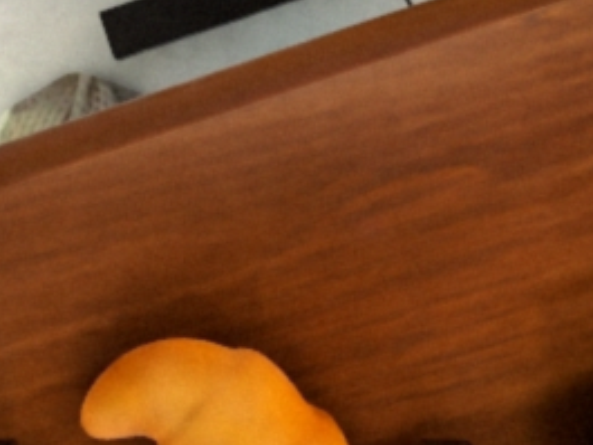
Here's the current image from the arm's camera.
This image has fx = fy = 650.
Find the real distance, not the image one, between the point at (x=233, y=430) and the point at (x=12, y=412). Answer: 41 millimetres
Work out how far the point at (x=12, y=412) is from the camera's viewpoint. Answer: 108 millimetres
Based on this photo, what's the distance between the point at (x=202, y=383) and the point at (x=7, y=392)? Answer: 37 millimetres
